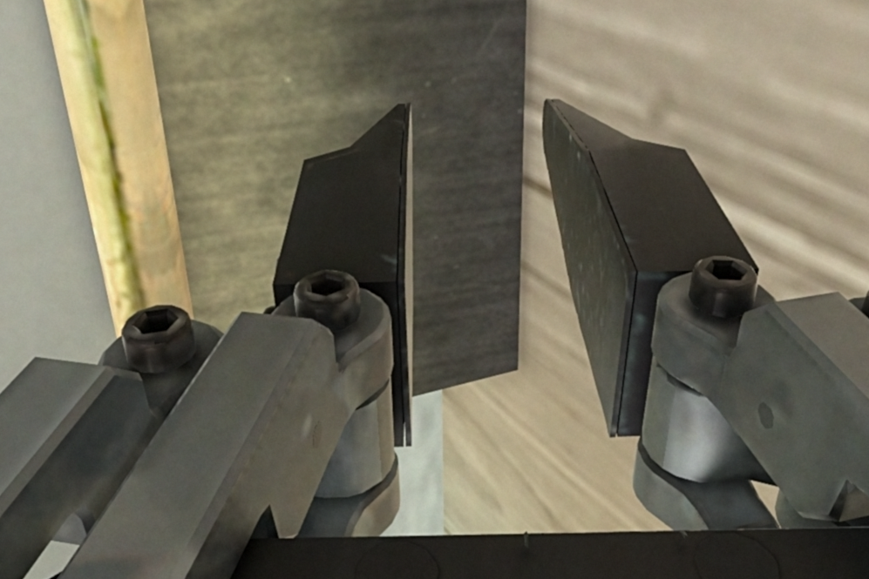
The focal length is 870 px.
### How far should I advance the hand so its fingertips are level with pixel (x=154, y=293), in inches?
1.1 in in the pointing direction.

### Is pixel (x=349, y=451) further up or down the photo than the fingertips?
In the photo, pixel (x=349, y=451) appears further down.

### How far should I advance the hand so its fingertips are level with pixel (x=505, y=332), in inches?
2.2 in in the pointing direction.

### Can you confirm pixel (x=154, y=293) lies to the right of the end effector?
no

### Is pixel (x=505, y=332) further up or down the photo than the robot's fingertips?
In the photo, pixel (x=505, y=332) appears further down.

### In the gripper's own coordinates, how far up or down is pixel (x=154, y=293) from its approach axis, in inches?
Move 2.0 in down.

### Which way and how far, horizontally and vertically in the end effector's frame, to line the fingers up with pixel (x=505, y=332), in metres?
It's 0.012 m right and 0.083 m down.

